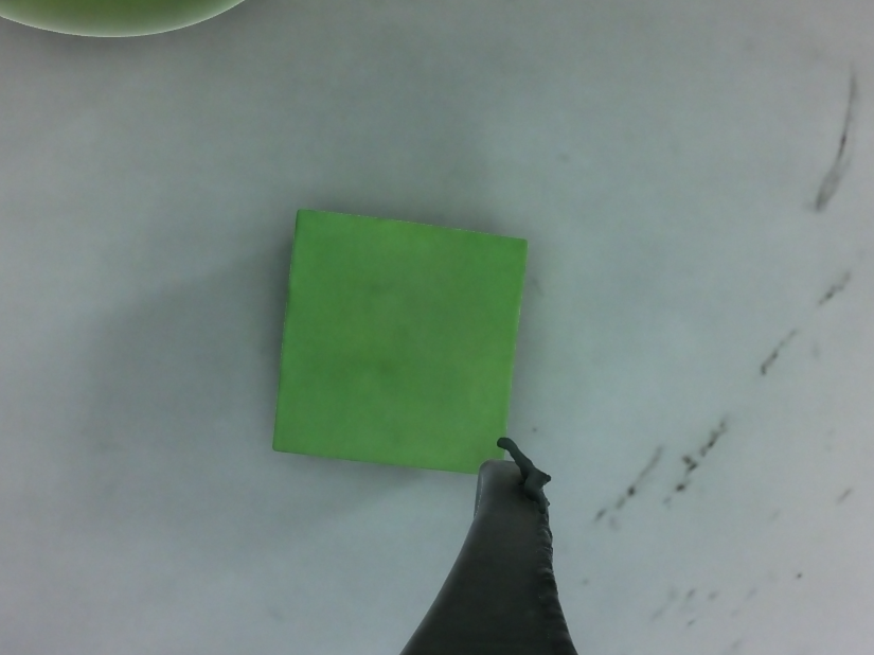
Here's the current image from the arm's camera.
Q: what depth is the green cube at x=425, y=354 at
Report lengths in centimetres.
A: 14.3 centimetres
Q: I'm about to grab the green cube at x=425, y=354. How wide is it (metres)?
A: 0.033 metres
